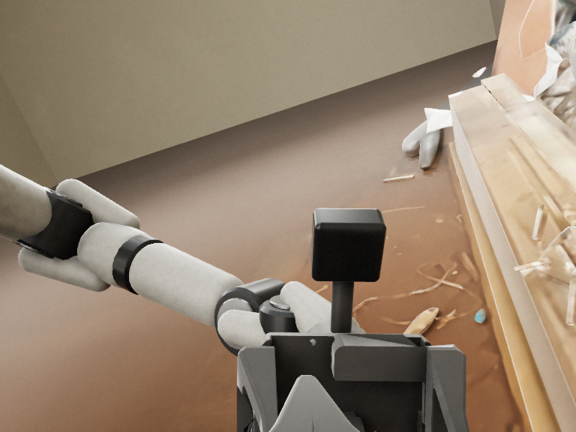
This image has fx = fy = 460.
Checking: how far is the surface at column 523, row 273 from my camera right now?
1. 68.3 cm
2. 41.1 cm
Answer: 2. 41.1 cm
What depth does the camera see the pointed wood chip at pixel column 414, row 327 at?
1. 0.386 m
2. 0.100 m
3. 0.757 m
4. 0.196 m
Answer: 3. 0.757 m
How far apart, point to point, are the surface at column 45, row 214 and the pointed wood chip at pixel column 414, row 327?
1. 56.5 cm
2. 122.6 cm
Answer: 1. 56.5 cm
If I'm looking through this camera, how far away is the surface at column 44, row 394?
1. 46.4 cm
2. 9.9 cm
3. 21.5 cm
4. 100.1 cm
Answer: 4. 100.1 cm
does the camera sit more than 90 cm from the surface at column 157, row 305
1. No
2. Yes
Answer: 2. Yes
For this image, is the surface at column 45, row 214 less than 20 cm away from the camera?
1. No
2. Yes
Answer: 1. No
